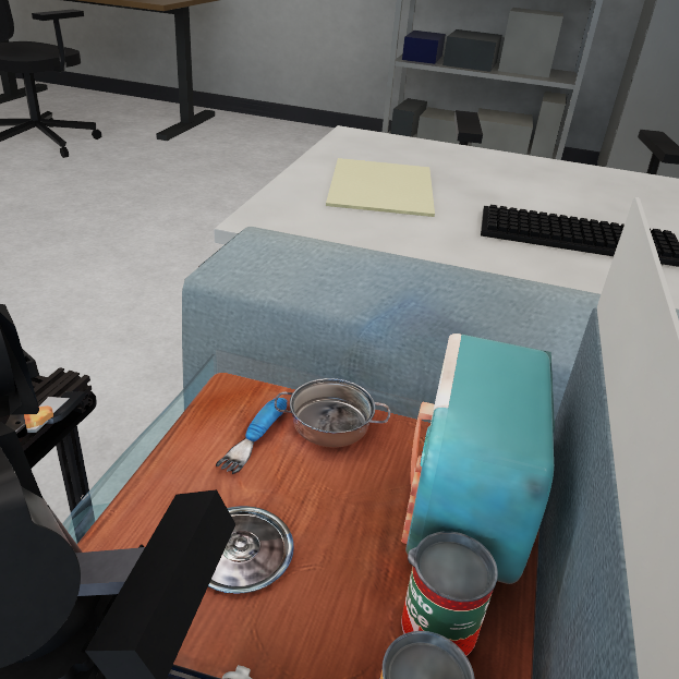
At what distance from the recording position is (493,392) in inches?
22.94

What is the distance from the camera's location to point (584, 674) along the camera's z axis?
16.09 inches

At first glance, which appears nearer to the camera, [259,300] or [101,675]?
[101,675]

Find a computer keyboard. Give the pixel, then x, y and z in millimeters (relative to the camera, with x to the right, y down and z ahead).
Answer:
[601,234], at (476, -190, 1187)

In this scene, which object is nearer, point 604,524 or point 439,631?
point 604,524

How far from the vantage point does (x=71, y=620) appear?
321mm

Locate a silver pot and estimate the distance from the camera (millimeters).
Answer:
(332, 415), 778 millimeters

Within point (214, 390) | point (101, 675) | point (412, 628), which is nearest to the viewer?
point (101, 675)

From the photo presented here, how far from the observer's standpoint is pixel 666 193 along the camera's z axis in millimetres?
1470

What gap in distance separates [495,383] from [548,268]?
0.566 metres

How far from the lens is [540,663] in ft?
1.778

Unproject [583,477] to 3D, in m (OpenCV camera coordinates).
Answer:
(0.198, 0.112, 0.530)

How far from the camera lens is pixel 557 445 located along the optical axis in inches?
26.93

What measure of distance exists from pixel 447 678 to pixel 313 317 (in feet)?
1.634

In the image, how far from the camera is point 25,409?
0.299 meters

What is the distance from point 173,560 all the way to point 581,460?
380 mm

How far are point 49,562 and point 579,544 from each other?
0.392 metres

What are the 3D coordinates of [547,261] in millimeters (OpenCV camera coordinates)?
(358, -135, 1122)

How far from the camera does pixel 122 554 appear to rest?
31.3cm
